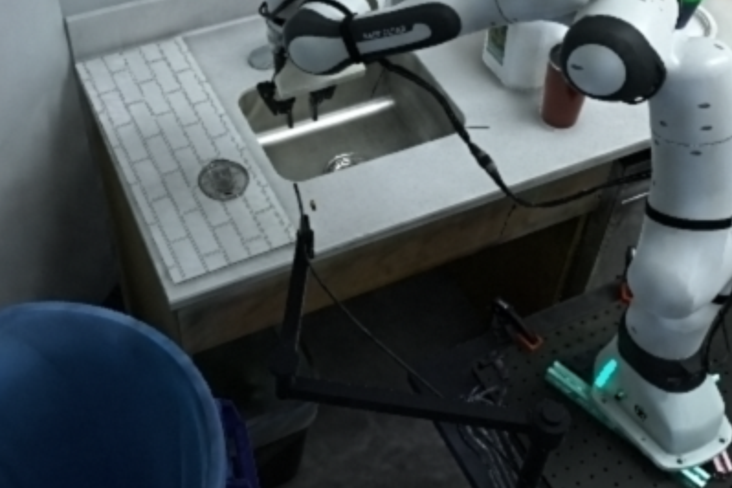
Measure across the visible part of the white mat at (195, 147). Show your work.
Real span ≈ 22.0 cm
Opposite edges: (126, 179), (235, 130)
Span in pixels = √((235 - 126)² + (179 - 130)²) = 120 px
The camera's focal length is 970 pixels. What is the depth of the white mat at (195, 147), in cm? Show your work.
Depth = focal length × real span / span in pixels = 970 × 22.0 / 120 = 177.8 cm
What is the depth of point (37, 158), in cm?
191.5
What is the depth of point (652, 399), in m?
1.414
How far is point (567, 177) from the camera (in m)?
1.801
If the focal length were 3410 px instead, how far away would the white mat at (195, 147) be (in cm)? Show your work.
Depth = focal length × real span / span in pixels = 3410 × 22.0 / 120 = 625.2 cm
